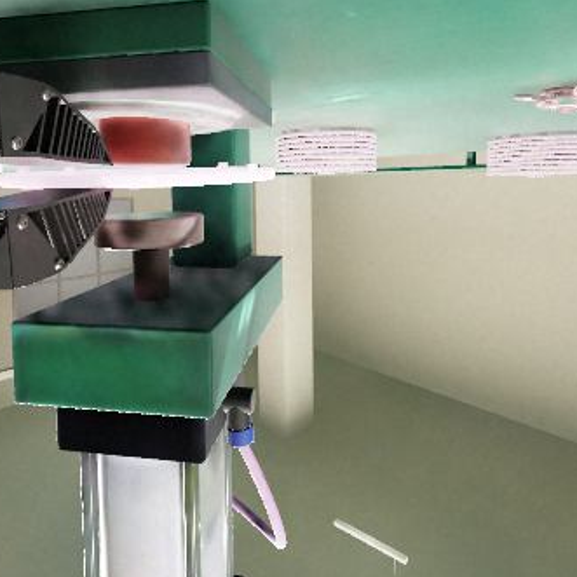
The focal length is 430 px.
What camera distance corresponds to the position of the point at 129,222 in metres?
0.208

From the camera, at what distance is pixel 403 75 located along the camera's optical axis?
0.260 metres

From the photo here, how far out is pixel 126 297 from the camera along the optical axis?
0.816 ft

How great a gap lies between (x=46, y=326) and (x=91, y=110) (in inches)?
4.04

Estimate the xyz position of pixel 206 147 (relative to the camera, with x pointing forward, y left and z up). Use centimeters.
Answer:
(30.3, 6.3, 11.4)

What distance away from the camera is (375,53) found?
21.1cm

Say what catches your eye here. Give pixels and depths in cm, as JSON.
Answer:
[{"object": "press machine", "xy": [166, 366], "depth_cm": 20.2}, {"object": "pink fan grille", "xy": [32, 182], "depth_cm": 16.7}]

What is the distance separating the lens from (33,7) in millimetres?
145

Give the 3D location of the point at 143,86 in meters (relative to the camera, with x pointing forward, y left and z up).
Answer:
(0.150, 0.056, 0.081)

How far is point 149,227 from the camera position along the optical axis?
8.27 inches

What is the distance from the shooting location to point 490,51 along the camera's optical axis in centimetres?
21.2

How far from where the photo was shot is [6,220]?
4.44 inches
